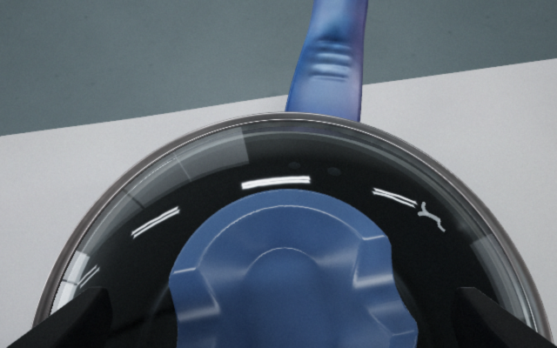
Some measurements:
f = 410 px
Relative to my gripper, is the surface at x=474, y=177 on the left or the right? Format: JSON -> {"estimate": "right"}
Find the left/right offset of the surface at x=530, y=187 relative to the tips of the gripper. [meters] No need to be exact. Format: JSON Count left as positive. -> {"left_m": -0.16}
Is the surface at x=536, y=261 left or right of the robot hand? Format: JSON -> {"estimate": "right"}
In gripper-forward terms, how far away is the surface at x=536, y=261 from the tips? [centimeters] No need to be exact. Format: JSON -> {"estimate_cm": 11}
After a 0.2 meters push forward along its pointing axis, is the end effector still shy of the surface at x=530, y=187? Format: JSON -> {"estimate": false}
